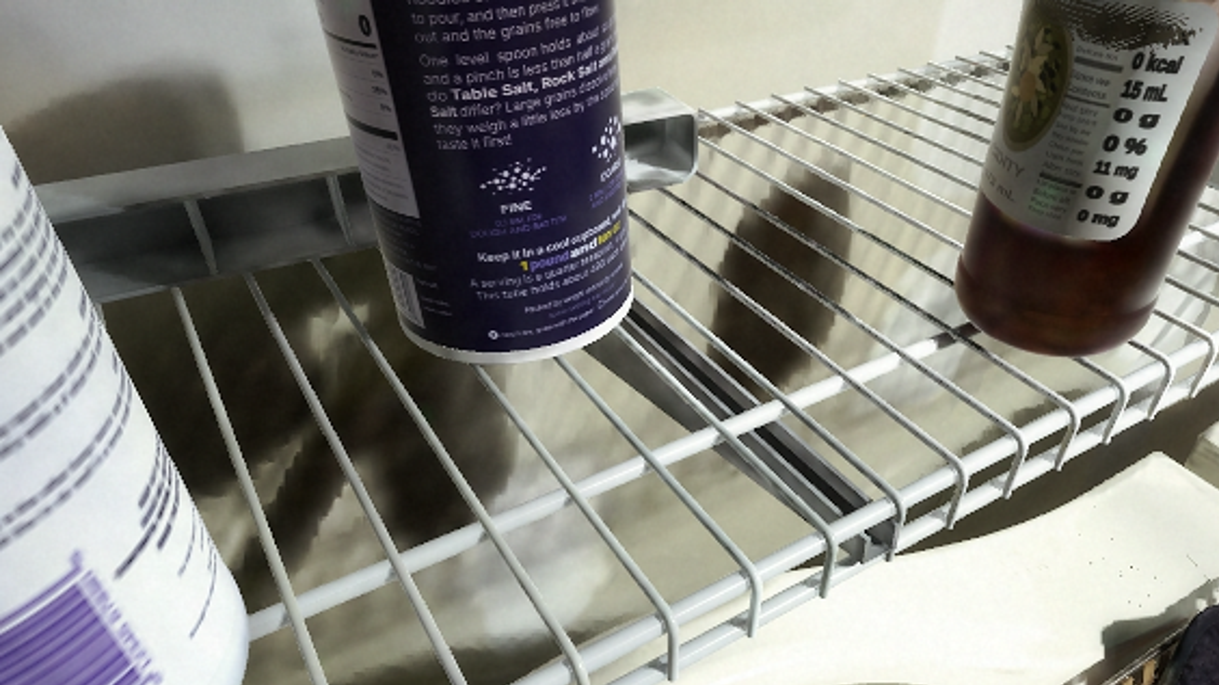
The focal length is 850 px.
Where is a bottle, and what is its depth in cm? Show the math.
Location: (1133, 78)
Edges: (992, 134), (1205, 188)
Apparent size = √((1205 − 992)² + (188 − 134)²) = 220 px
Real size ≈ 6.4 cm
Depth = focal length × real size / apparent size = 850 × 6.4 / 220 = 24.7 cm
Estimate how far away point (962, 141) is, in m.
0.666
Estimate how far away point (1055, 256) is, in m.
0.265
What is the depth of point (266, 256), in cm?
33.5
